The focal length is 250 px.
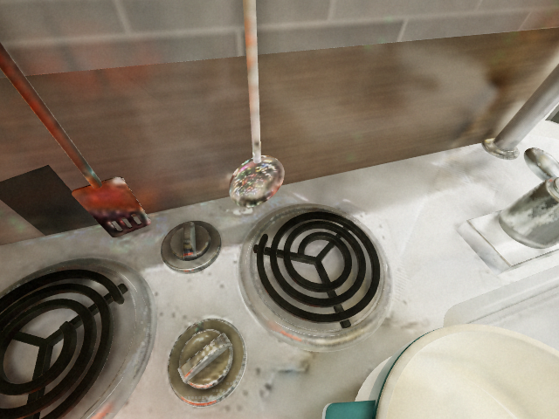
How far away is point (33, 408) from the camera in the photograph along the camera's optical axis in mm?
143

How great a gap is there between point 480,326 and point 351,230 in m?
0.121

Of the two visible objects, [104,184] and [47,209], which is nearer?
[104,184]

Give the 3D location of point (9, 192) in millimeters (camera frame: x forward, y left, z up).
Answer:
(190, 206, 13)

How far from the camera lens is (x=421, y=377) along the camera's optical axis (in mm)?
160

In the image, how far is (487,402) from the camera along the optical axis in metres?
0.153

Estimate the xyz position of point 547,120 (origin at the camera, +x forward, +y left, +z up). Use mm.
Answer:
(295, -306, 102)

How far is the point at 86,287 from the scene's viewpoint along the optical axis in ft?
0.614

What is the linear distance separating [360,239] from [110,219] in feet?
0.649

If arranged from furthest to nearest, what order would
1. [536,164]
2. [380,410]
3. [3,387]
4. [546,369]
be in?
1. [536,164]
2. [3,387]
3. [546,369]
4. [380,410]

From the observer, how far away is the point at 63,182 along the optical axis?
19.8 cm

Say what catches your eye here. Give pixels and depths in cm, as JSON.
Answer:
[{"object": "tap lever", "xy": [542, 165], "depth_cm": 24.7}, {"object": "round utensil", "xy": [258, 177], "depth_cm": 19.8}, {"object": "stove knob", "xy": [203, 351], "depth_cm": 16.3}, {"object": "turner", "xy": [120, 200], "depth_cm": 16.3}]

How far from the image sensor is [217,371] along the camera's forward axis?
164 mm

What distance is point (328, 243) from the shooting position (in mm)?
227

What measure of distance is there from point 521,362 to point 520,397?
0.034m

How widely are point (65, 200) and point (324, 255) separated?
224mm

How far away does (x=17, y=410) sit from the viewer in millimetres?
142

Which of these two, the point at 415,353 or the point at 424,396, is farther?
the point at 424,396
